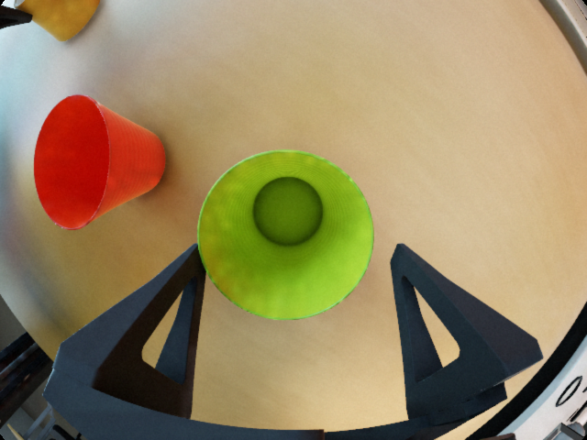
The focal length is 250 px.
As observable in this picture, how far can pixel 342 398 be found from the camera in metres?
0.226

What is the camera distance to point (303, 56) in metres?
0.161

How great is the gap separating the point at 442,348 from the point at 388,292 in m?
0.114

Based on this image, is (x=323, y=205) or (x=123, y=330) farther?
(x=323, y=205)

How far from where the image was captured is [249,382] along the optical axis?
21.9cm

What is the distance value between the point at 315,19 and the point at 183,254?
19.3 centimetres

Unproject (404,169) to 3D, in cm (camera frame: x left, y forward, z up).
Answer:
(-8.5, 17.8, 3.9)

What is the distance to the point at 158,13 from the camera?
0.147 metres

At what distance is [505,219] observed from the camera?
0.187 meters

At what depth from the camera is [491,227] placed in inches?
7.41

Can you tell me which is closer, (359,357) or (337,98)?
(337,98)

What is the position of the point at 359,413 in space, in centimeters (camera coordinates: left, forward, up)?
(-8.0, 23.3, -23.6)

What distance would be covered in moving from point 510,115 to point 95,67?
1.333 feet

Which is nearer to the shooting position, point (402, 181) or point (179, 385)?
point (179, 385)

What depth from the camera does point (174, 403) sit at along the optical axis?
7.0 centimetres

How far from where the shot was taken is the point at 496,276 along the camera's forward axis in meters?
0.199

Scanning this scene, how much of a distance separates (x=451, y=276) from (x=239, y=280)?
191 mm
